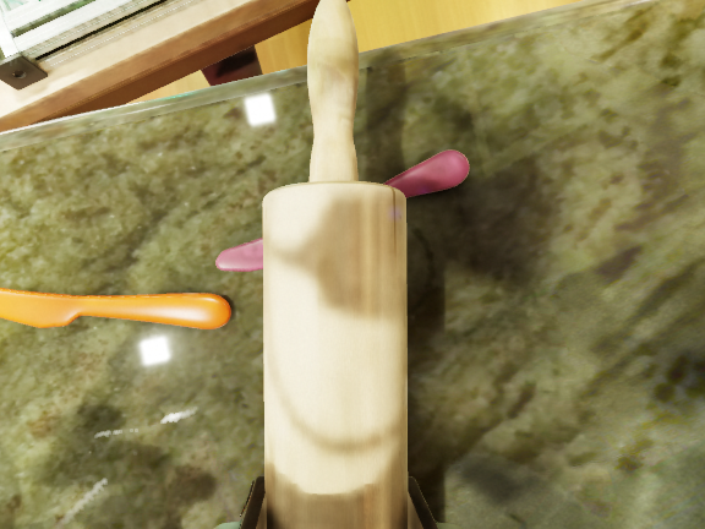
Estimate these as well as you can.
<question>Between the rolling pin located at (x=354, y=403) and the orange knife located at (x=4, y=300), what's closest to the camera?</question>
<answer>The rolling pin</answer>
<question>Report the depth value at the pink knife located at (x=425, y=179). Measure in cm. A rough figure will do. Say it as you would aloud.</question>
<answer>Twenty-two centimetres</answer>
<question>what is distance of the point at (x=261, y=293) to the camera
Measure in cm. A rough figure will do. Say it as you would aloud.</question>
<answer>Twenty-two centimetres</answer>
<question>Say the depth of the point at (x=34, y=398). Measure in cm. A rough figure will do. Say it as you would aloud.</question>
<answer>Twenty centimetres</answer>
